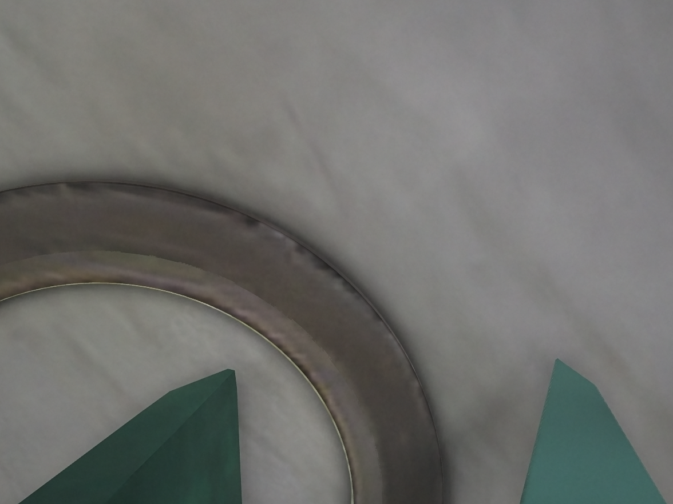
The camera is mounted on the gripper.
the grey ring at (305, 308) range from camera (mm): 118
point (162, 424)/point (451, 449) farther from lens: point (451, 449)
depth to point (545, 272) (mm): 122
